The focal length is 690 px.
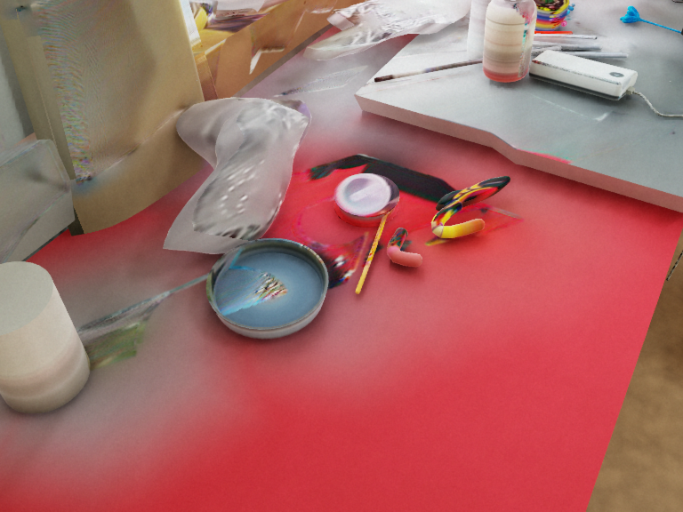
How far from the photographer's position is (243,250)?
2.857 ft

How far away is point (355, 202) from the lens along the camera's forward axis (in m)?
0.930

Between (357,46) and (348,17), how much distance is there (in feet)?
0.253

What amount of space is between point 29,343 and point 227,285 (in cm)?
25.3

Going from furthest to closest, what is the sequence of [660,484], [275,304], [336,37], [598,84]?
[660,484] > [336,37] > [598,84] > [275,304]

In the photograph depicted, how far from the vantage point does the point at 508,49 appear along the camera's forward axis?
104.3cm

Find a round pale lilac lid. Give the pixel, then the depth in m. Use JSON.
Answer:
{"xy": [369, 195], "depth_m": 0.939}

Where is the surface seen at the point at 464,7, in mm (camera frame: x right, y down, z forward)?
(216, -439, 1231)

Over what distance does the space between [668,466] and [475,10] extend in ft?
3.347

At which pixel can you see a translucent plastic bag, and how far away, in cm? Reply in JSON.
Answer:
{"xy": [253, 126], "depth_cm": 88.7}

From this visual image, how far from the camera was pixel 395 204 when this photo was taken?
0.925m

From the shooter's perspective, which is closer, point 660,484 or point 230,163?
point 230,163

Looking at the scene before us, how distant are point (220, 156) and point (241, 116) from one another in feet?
0.193

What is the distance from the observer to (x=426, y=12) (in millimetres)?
1189

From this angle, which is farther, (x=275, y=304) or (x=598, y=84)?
(x=598, y=84)

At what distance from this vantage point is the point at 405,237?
89.0cm

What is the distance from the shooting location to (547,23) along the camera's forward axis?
1220 millimetres

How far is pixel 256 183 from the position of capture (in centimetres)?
88.6

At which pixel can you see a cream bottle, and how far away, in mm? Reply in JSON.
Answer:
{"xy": [499, 44], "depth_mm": 1043}

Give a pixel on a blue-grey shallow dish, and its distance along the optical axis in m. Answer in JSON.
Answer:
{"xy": [259, 282], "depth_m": 0.848}

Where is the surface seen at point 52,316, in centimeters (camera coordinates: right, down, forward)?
(-28.8, 6.0, 67.1)

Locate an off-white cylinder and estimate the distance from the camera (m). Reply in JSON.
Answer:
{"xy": [37, 335], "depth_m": 0.660}
